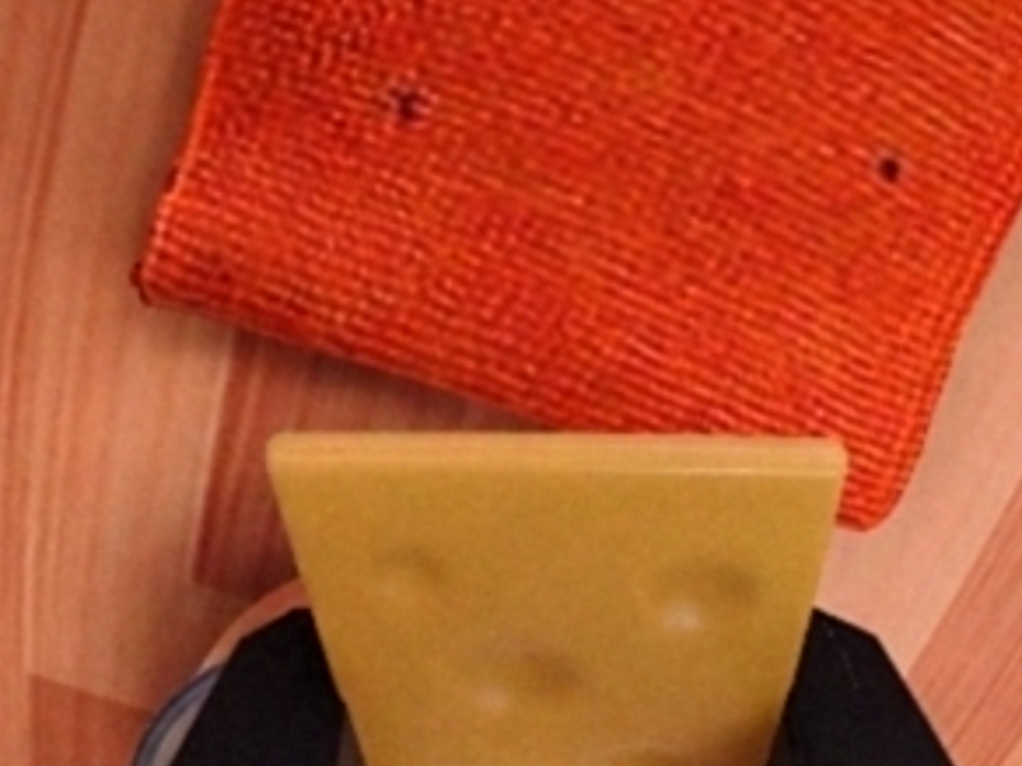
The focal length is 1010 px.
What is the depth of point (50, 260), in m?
0.129
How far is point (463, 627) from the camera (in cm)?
7.5
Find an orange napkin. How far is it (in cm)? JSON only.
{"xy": [498, 40], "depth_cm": 11.2}
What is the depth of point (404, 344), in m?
0.125
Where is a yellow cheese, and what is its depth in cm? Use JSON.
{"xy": [502, 589], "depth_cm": 7.1}
